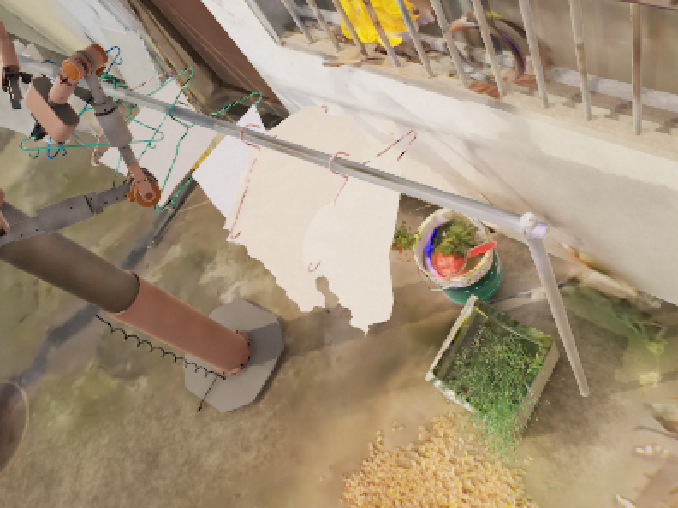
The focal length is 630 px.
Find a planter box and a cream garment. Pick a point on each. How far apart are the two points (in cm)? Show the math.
Planter box: at (502, 383), depth ~ 224.8 cm
Cream garment: at (358, 259), depth ~ 155.4 cm
Offset across the image ~ 71.1 cm
Depth offset = 224.8 - 155.4 = 69.4 cm
Straight-line distance = sqrt(offset across the image**2 + depth offset**2) = sqrt(71.1**2 + 69.4**2) = 99.4 cm
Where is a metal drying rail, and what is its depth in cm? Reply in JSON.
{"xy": [368, 175], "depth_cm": 136.0}
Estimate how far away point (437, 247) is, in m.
2.512
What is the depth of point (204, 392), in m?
2.923
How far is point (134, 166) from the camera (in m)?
1.606
